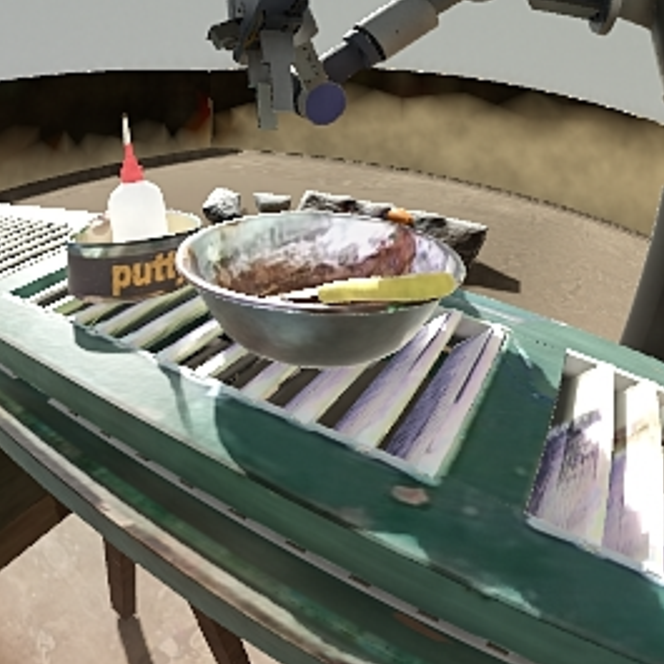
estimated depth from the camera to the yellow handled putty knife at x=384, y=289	28.1 cm.
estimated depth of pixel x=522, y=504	24.2 cm.
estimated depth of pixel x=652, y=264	71.8 cm.
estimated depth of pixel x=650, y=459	27.7 cm.
